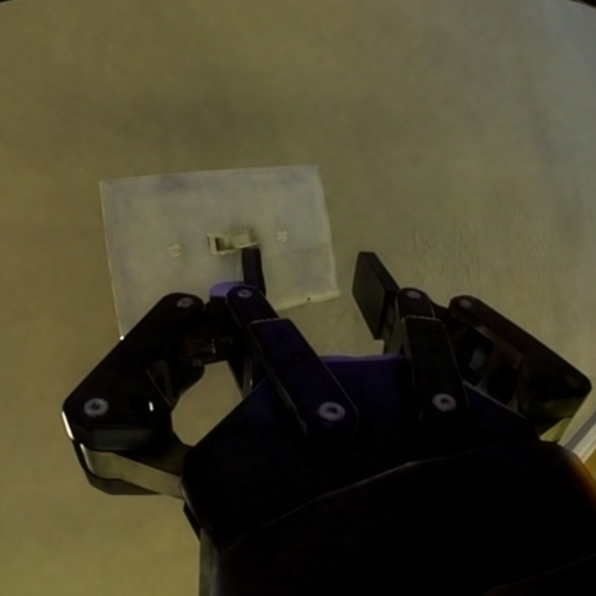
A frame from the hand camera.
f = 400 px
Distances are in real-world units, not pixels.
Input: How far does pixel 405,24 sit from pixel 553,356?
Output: Pixel 553,356 and pixel 405,24 are 30.2 centimetres apart.
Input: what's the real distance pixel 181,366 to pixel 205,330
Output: The 3D distance between pixel 181,366 and pixel 205,330 comes to 1.8 centimetres.
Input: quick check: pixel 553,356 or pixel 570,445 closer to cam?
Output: For pixel 553,356 versus pixel 570,445, closer to the camera is pixel 553,356.
